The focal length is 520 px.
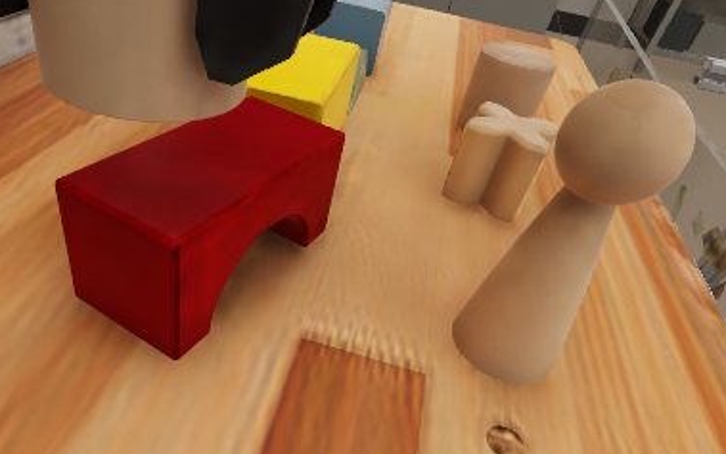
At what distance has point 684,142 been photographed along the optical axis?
3.44 inches

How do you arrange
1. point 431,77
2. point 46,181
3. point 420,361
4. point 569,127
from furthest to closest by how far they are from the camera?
point 431,77 > point 46,181 > point 420,361 > point 569,127

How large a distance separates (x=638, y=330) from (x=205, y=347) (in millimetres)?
109

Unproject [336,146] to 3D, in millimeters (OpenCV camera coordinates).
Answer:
(-7, -19, 126)

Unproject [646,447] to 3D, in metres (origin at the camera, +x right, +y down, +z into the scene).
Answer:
(0.057, 0.045, 0.109)

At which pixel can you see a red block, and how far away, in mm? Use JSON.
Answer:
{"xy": [146, 204], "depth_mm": 88}

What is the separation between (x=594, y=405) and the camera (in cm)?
11.5

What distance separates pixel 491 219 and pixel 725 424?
78 mm

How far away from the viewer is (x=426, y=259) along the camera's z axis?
145 millimetres

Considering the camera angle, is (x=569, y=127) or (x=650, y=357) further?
(x=650, y=357)

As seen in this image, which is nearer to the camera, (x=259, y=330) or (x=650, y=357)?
(x=259, y=330)

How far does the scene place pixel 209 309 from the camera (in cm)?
10.1

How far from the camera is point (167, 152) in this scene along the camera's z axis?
0.104 m

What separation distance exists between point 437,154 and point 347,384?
0.118 m

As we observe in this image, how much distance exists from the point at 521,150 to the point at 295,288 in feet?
0.259

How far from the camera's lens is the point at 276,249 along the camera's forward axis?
134mm

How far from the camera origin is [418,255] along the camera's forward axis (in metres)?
0.146

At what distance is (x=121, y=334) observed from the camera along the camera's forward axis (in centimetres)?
10.0
